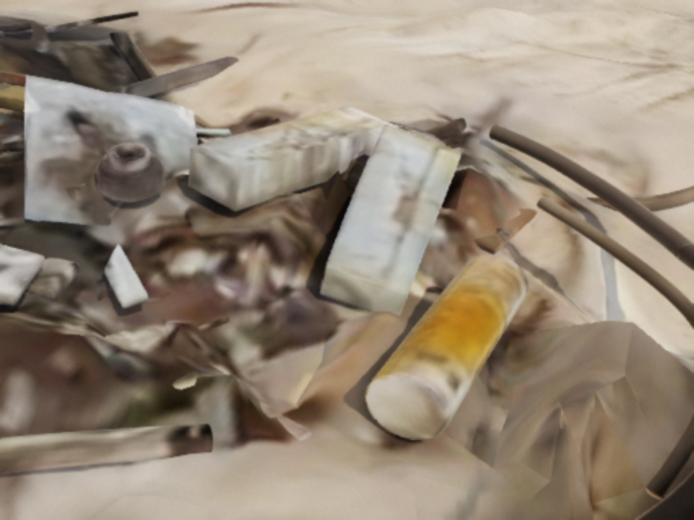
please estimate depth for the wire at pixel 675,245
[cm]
15.3 cm
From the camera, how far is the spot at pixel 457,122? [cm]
21.4 cm
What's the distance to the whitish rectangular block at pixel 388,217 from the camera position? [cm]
15.3 cm
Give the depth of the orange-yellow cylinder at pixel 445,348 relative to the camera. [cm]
12.1 cm
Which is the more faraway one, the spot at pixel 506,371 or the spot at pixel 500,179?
The spot at pixel 500,179
